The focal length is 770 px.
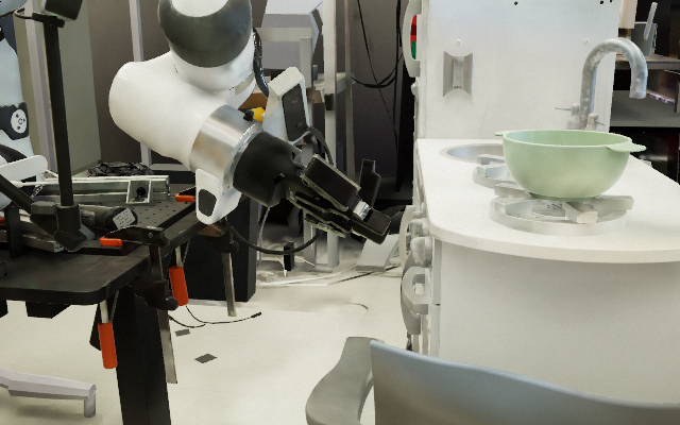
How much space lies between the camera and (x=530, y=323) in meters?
0.774

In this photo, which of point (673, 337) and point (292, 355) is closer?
point (673, 337)

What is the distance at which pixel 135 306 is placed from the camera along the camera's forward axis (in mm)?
1255

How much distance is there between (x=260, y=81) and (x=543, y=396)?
1.550 feet

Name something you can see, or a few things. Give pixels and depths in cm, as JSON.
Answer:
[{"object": "oven knob", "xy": [424, 260], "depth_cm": 80.8}, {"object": "green pot", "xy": [540, 155], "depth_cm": 69.5}, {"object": "fridge door", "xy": [418, 6], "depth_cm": 120.7}, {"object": "tap spout", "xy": [584, 106], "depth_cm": 107.1}]

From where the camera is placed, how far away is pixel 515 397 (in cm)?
65.9

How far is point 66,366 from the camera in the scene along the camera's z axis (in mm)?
2444

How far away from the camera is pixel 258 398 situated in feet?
7.307

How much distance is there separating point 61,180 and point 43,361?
180.0cm

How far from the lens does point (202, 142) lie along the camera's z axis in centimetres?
83.3

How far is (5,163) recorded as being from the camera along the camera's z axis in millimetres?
1056

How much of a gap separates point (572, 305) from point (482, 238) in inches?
5.65

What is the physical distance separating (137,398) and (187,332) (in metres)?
1.401

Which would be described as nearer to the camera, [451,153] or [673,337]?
[673,337]

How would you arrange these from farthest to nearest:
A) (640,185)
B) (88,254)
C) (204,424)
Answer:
(204,424)
(88,254)
(640,185)

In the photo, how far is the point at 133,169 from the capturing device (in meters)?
1.539

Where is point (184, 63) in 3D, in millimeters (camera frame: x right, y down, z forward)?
(-172, -165, 848)

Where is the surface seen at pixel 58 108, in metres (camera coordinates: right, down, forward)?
(-0.311, -0.115, 0.848)
